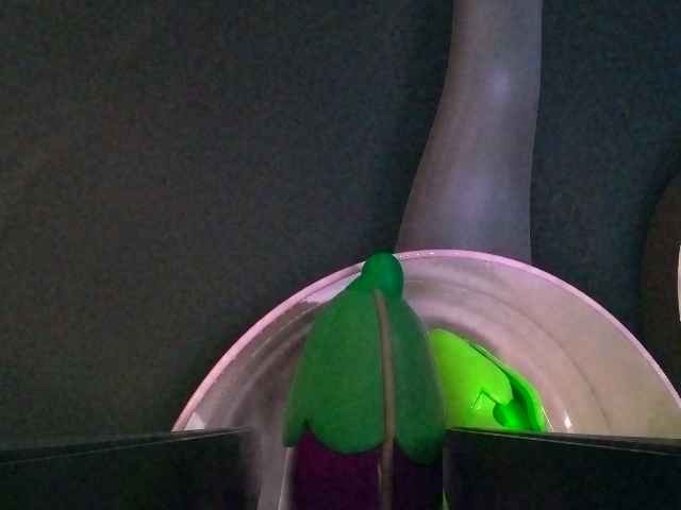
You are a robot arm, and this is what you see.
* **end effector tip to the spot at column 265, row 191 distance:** 0.064 m
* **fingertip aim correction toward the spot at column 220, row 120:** Left 0.033 m / up 0.055 m
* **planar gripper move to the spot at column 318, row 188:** Left 0.008 m / up 0.038 m
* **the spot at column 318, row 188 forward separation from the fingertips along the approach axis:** 0.050 m
